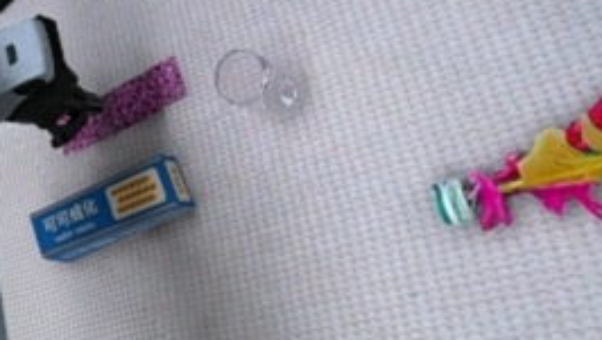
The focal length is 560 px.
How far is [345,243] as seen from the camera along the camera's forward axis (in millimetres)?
604

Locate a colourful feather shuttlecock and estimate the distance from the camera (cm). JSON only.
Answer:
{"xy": [566, 162], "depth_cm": 53.0}

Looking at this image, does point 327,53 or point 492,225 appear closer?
point 492,225

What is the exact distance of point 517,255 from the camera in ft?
1.840

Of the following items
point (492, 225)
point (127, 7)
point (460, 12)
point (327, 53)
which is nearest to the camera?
point (492, 225)

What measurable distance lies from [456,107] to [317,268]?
0.667 ft

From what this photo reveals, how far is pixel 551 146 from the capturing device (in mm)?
533

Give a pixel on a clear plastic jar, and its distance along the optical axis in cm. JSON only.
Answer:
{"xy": [241, 78], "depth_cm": 59.5}

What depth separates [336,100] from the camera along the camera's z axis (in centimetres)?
61.2

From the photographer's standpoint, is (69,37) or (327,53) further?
(69,37)

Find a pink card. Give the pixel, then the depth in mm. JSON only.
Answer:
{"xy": [130, 103], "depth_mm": 685}

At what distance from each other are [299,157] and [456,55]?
17.7 cm

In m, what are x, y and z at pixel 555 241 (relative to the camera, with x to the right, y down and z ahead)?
(0.193, 0.051, 0.553)

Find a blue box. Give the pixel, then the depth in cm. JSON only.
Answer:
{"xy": [105, 214], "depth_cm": 64.9}

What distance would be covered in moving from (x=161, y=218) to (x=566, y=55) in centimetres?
42.0

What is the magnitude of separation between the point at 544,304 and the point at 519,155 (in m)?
0.121

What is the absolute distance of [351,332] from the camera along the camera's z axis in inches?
23.58

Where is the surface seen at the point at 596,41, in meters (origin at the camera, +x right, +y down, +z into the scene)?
(0.232, -0.113, 0.548)

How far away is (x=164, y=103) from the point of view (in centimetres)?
67.3

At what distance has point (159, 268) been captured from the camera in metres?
0.667

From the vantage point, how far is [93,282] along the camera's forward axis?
0.696m
